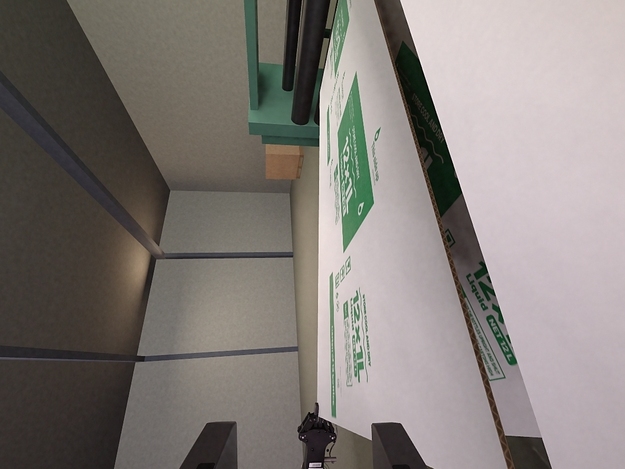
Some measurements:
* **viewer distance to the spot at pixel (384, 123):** 390 mm.
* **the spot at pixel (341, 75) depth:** 782 mm.
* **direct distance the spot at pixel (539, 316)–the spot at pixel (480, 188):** 68 mm.
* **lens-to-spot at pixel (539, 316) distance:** 114 mm.
